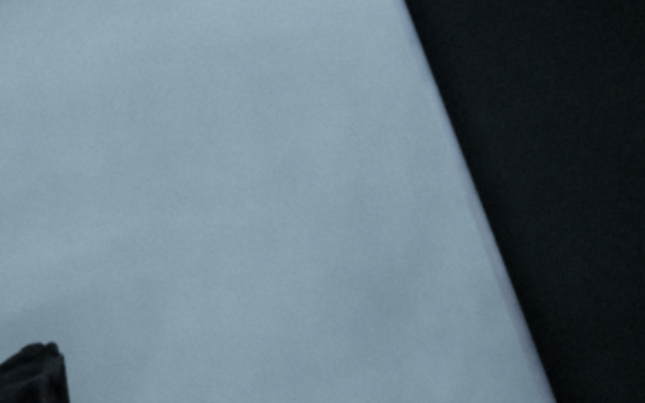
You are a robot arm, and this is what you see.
Estimate depth: the point at (530,185). Measure in inches. A rough figure will do. Just the number. 6
Taking depth into account, what's the distance between the point at (356,218) and the point at (425,117) (inches)? A rough figure will do. Just the number. 1
From where this photo was taken, how far away is the point at (217,29) (inches)? A rough figure will do. Just the number. 6
What's the camera's distance to the point at (548,154) (inches)? A rough figure will do. Just the number. 6
Quick one: depth of the point at (356,218) (inches)? A rough figure will do. Just the number. 6
